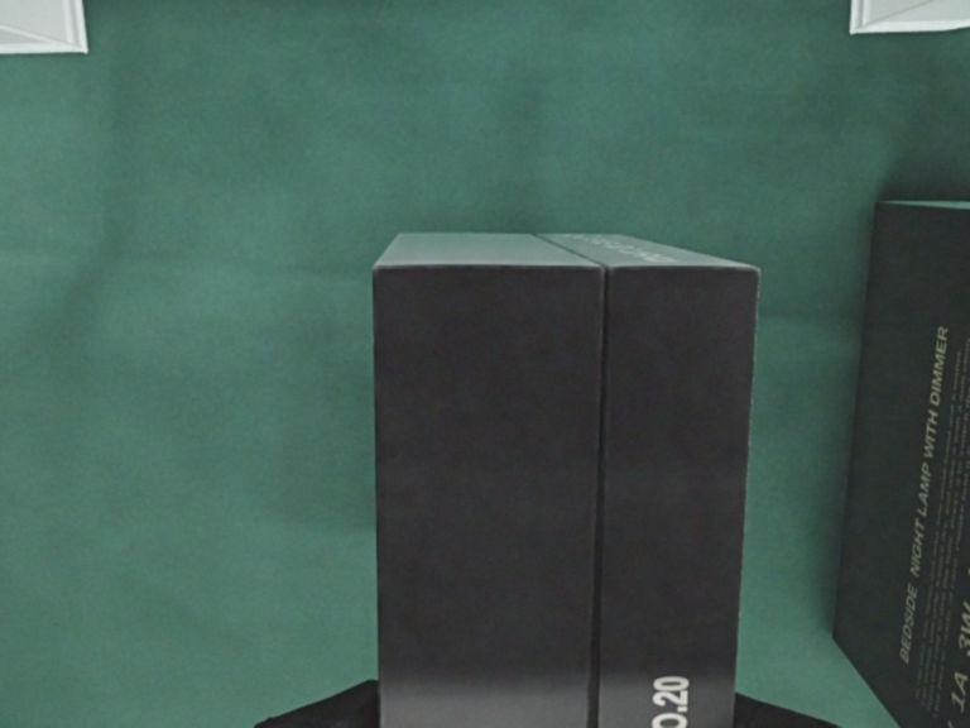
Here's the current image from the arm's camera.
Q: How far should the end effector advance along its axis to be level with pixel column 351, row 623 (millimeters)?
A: 126
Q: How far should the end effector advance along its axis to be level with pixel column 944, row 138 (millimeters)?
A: 134
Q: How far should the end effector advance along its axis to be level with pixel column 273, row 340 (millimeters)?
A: 130
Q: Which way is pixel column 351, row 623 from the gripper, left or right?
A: left
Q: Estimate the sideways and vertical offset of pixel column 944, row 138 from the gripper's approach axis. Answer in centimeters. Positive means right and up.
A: [+12.4, +9.0]
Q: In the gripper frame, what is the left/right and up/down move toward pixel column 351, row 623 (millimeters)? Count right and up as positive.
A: [-52, -64]
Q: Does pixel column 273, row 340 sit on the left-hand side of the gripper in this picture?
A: yes
